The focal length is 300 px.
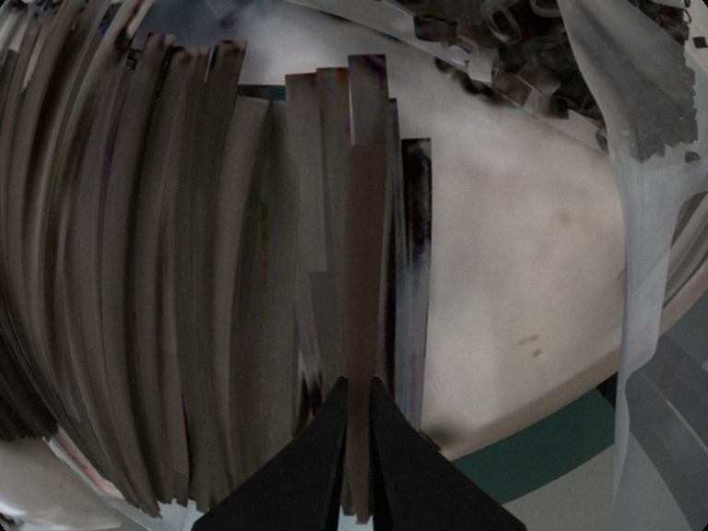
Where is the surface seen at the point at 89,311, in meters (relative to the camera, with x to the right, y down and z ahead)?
(-0.096, 0.017, 0.079)

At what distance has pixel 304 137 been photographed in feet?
0.283

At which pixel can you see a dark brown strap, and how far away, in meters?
(368, 211), 0.075 meters

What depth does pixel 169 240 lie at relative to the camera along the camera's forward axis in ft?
0.277

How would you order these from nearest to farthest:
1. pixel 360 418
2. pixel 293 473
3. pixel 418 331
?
pixel 293 473 < pixel 360 418 < pixel 418 331

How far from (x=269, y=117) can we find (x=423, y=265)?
0.268ft

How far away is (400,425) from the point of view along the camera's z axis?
67mm

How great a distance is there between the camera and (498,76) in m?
0.082

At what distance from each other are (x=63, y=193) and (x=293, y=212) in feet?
0.259

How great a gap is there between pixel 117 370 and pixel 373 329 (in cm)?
10.4

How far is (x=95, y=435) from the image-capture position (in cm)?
10.7

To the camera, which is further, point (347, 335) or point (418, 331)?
point (418, 331)

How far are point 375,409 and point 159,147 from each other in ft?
0.321

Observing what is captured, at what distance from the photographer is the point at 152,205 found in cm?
7.7

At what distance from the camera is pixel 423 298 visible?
0.416 feet

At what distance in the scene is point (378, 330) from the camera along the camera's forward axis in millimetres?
121

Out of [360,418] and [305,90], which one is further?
[360,418]

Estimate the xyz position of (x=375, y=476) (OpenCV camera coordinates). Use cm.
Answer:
(0.7, 6.5, 7.8)
